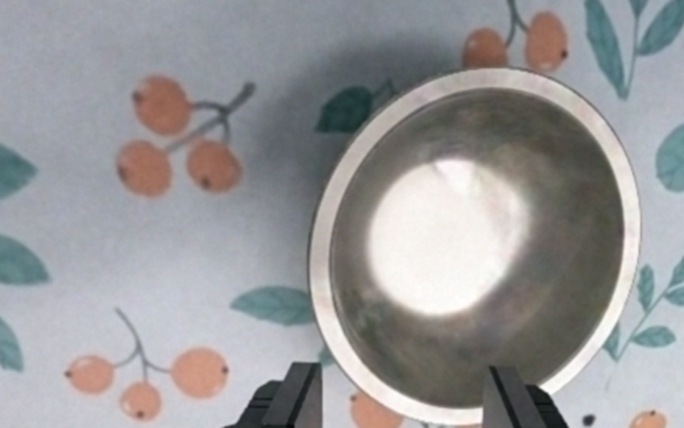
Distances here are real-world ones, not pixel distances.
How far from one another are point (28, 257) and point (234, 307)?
7.3 cm

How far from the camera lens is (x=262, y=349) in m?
0.258

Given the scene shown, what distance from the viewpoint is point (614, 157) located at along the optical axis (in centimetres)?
23.2

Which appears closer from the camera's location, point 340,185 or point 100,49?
point 340,185

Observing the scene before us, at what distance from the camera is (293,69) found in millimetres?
245

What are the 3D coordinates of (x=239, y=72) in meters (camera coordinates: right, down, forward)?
(-0.036, -0.050, 0.241)

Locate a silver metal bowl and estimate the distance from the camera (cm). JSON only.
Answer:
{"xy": [532, 260], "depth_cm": 27.4}

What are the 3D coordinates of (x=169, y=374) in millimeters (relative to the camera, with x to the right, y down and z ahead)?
(-67, 65, 250)

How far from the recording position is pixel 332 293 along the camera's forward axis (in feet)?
0.703

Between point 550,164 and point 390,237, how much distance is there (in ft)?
0.242

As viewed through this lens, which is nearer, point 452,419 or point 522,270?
point 452,419

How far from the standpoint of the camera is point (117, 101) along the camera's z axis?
0.233 metres

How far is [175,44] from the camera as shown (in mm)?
235

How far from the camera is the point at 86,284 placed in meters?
0.239

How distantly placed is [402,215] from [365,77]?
0.187 feet

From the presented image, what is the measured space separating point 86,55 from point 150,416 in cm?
13.6

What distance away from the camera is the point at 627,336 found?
0.983ft

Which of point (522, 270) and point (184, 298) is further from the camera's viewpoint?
point (522, 270)
